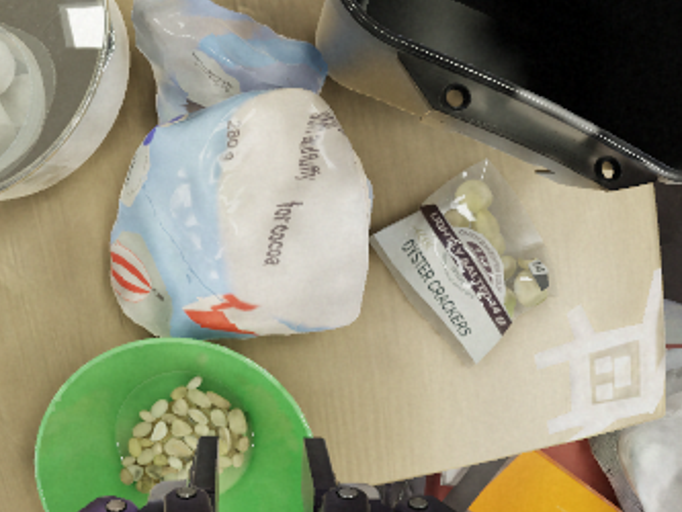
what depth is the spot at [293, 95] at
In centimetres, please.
31.0 centimetres.
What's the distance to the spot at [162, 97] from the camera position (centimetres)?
Around 35.2 centimetres.
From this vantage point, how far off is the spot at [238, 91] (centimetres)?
It's 32.3 centimetres away.
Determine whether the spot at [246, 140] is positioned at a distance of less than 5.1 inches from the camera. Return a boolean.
False
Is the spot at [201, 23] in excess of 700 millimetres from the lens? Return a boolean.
False
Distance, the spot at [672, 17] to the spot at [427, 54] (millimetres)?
Roughly 180 millimetres in a straight line.
